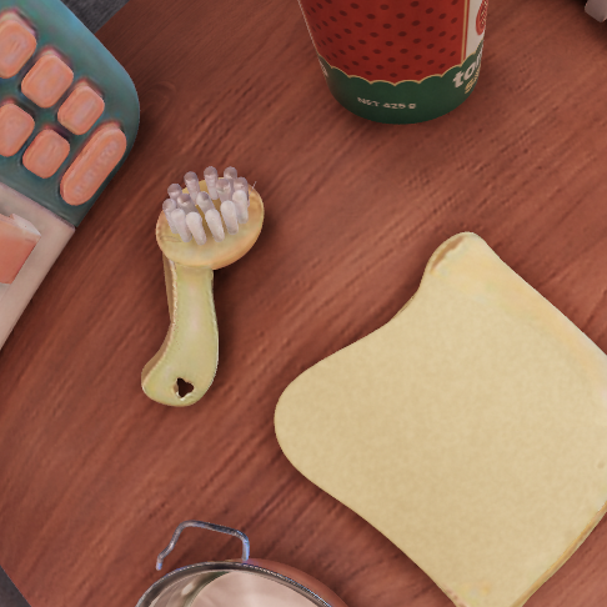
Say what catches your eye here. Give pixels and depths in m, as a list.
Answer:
- yellow brush (214,235): 0.174 m
- pale yellow slab (475,491): 0.151 m

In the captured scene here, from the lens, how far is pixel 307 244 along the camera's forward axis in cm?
19.3

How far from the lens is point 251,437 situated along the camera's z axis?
7.21 inches

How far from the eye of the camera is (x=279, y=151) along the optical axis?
0.20 meters

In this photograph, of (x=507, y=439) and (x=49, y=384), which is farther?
(x=49, y=384)

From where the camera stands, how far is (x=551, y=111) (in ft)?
0.60

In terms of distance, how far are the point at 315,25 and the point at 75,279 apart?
14.6 centimetres

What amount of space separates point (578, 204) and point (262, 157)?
12.6cm

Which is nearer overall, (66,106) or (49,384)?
(66,106)

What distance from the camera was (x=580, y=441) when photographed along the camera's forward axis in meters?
0.15

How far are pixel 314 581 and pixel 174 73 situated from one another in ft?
0.76

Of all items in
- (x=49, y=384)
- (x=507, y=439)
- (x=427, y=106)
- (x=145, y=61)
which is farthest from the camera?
(x=145, y=61)

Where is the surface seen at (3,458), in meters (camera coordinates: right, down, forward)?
(-0.150, 0.067, 0.212)

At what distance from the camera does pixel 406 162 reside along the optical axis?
191mm

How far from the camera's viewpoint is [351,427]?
16.6 cm

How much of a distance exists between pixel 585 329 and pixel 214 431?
0.14 meters

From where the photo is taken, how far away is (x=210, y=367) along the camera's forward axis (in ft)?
0.60

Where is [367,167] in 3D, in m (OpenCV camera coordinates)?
(0.024, -0.054, 0.194)
